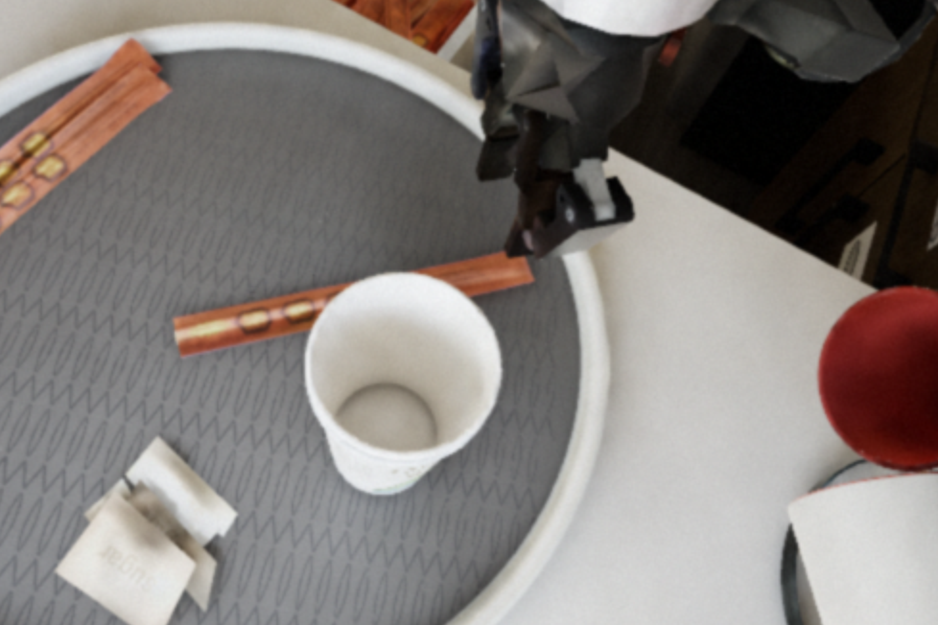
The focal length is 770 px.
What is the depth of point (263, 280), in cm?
48.0
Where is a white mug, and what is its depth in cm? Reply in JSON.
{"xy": [912, 369], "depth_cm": 44.0}
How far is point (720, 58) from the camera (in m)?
1.522
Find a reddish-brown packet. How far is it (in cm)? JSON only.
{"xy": [215, 330], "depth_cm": 45.4}
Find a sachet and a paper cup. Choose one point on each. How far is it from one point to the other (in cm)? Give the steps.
Sachet: at (135, 551), depth ≈ 39.4 cm
Paper cup: at (417, 372), depth ≈ 43.0 cm
Gap across the image ≈ 16.6 cm
Depth gap = 43.0 - 39.4 = 3.6 cm
Total distance = √(gap across the image² + depth gap²) = √(16.6² + 3.6²) = 17.0 cm
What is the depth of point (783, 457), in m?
0.514
